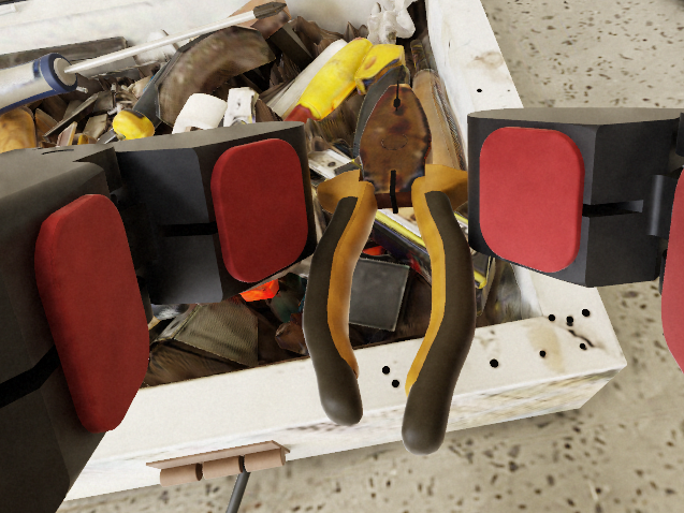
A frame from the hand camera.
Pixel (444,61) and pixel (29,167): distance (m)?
Roughly 0.282 m

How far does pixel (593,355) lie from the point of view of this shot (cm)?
Roughly 19.3 cm

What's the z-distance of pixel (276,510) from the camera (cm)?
Roughly 26.3 cm

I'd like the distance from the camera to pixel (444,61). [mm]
Roughly 323 mm

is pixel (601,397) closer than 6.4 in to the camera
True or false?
False

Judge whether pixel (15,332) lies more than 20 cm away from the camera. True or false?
False

